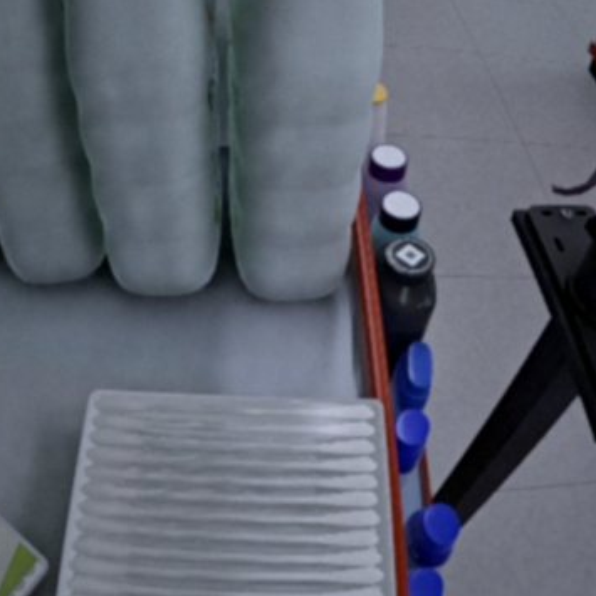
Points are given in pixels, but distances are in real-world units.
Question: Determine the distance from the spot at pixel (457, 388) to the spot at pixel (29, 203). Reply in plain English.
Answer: The spot at pixel (457, 388) and the spot at pixel (29, 203) sit about 1370 mm from each other.

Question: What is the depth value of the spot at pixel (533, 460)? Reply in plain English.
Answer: The spot at pixel (533, 460) has a depth from the camera of 1346 mm.

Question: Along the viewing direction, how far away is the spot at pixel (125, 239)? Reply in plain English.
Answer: In camera coordinates, the spot at pixel (125, 239) has a depth of 196 mm.

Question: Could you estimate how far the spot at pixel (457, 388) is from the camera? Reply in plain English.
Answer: The spot at pixel (457, 388) appears at a camera distance of 1454 mm.

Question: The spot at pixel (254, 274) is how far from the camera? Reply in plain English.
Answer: In this image, the depth of the spot at pixel (254, 274) is roughly 211 mm.

